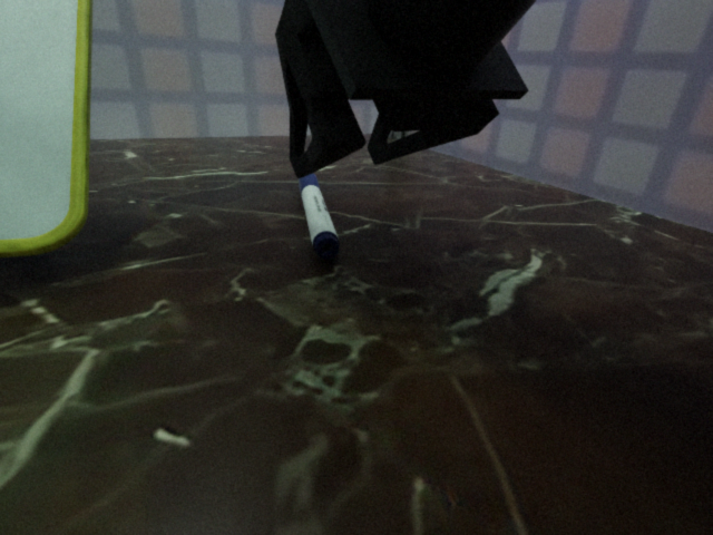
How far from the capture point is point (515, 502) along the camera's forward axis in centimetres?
10.4

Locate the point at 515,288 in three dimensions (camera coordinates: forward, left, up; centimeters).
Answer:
(21.2, -8.4, -1.1)

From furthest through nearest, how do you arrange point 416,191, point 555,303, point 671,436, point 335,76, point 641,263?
point 416,191
point 641,263
point 555,303
point 335,76
point 671,436

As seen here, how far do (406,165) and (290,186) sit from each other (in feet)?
0.569

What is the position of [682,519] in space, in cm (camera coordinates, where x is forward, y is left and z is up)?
(10.3, -8.3, -6.5)

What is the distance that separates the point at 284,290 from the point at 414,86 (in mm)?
108

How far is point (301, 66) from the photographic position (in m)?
0.172

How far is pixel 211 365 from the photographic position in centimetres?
14.5

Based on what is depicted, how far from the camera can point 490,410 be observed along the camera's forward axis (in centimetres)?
13.3

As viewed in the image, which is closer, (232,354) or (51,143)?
(232,354)

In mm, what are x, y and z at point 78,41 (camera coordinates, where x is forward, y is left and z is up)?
(213, 148, 120)

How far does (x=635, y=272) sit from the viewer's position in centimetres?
23.9

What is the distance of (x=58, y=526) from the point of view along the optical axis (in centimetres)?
9.3

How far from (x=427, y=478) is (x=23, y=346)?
15.1 cm

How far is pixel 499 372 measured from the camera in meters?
0.150

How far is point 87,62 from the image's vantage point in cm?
21.1

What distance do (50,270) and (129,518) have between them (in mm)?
158

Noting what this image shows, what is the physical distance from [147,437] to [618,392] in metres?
0.157

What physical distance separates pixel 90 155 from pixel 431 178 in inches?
14.69

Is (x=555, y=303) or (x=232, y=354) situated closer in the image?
(x=232, y=354)

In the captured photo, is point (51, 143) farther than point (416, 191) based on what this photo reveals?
No

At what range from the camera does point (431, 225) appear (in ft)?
0.965

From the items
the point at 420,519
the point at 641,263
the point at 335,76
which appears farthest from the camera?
the point at 641,263
